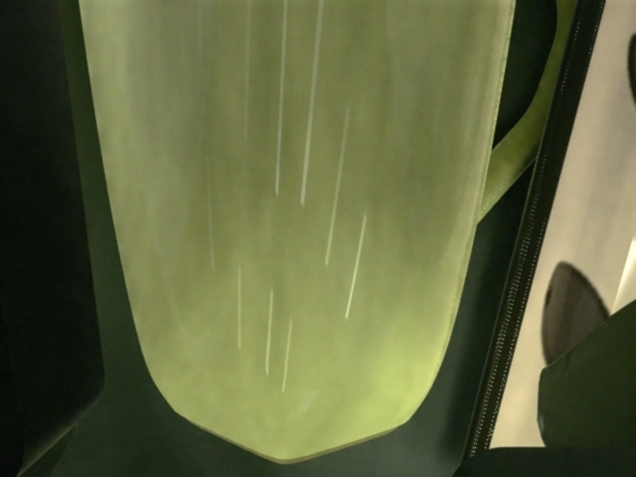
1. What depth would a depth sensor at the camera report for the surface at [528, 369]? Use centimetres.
15.9 cm
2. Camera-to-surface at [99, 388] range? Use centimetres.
2.1 cm
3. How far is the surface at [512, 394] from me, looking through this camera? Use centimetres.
15.6 cm
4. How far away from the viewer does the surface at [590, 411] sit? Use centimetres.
9.1 cm
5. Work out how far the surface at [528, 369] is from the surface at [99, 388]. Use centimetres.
15.3 cm
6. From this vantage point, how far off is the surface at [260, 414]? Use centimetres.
11.3 cm
